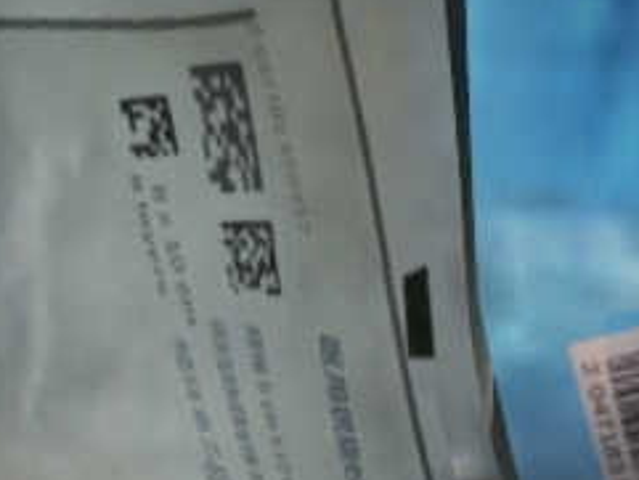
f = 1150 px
What's the camera's distance to the spot at (507, 118)? Give it in millimetres. -> 119 millimeters
Depth to the spot at (621, 33), please. Give it in millimetres. -> 114 millimeters
Along the viewing direction, how far away is the spot at (308, 17)? Give it in millimetres. -> 132 millimeters
What's the distance from my viewpoint to the spot at (266, 415)? Give it in millimetres. -> 147 millimeters
the depth at the spot at (221, 253)? Give it in millimetres. -> 146 millimeters
